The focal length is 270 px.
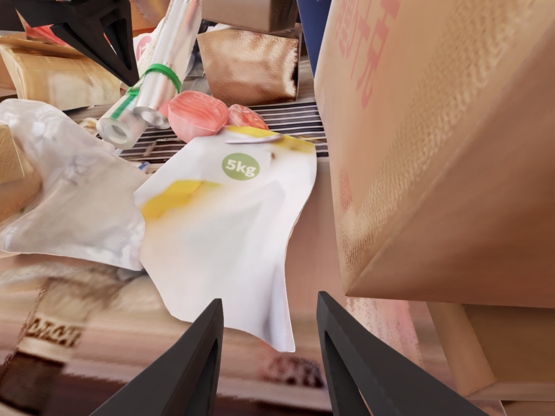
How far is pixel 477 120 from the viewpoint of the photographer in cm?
6.3

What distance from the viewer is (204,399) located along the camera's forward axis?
87 millimetres

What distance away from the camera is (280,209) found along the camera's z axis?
10.81 inches

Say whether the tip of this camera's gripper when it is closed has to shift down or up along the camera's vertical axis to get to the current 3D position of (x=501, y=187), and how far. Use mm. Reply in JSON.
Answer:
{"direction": "up", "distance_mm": 47}

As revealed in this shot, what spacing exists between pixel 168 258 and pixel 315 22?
0.337 meters

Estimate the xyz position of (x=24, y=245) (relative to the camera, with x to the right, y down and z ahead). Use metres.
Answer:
(-0.262, 0.038, 0.276)

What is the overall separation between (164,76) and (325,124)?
0.365m

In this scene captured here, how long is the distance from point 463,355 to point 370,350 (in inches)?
6.49

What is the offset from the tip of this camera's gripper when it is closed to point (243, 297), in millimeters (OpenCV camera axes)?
(-25, 33, 109)

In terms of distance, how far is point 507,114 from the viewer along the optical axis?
6.1cm

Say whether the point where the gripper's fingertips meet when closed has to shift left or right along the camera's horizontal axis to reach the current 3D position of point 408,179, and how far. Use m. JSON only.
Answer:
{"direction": "right", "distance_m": 0.047}

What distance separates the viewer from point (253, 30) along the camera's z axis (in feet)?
1.493

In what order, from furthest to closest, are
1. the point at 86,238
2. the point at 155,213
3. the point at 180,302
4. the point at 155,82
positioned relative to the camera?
the point at 155,82 → the point at 155,213 → the point at 86,238 → the point at 180,302

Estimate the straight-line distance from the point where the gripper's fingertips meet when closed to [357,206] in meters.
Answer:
0.063

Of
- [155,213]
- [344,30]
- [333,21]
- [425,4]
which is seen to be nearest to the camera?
[425,4]

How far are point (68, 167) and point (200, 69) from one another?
0.472m

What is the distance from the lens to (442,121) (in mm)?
75

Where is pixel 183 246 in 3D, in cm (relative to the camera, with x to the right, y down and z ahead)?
(-10.4, 4.3, 29.7)

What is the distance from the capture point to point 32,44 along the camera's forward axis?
0.494 m

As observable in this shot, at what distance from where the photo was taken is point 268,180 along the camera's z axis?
35.8 cm

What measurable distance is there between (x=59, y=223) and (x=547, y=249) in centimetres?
39.3

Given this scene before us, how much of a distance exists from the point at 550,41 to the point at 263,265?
19.6cm

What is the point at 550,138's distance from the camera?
0.211 ft

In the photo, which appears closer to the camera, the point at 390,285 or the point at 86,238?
the point at 390,285

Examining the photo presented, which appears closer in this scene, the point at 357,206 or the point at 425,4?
the point at 425,4

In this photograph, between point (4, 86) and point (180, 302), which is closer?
point (180, 302)

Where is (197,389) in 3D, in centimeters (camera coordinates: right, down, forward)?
(-2.7, 6.1, 8.9)
